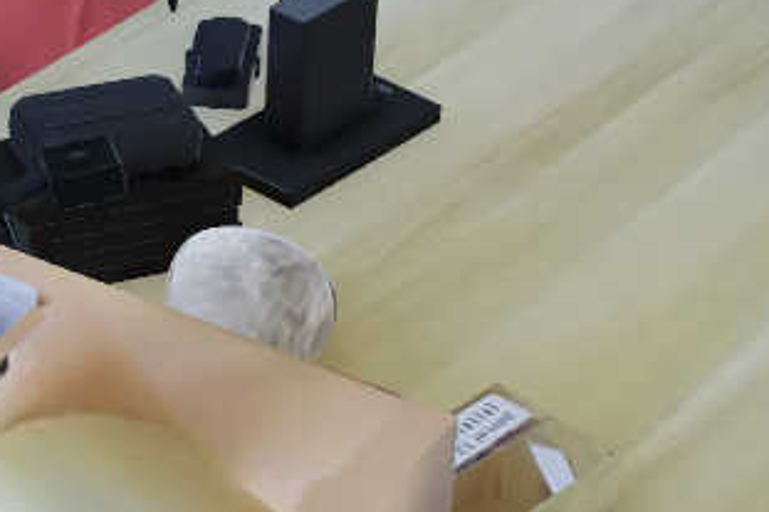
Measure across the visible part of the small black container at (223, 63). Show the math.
Physical size: about 5.5 cm
Opposite edges: (185, 56), (259, 68)
Size in pixels = sqrt((259 - 185)^2 + (68 - 56)^2) = 75 px
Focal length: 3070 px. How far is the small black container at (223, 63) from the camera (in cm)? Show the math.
Distance = focal length * physical size / size in pixels = 3070 * 5.5 / 75 = 225.1 cm
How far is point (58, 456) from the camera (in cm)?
131.1
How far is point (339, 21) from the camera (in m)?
2.098
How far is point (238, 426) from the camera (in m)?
1.332
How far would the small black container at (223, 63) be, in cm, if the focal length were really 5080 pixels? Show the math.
Distance = focal length * physical size / size in pixels = 5080 * 5.5 / 75 = 372.5 cm
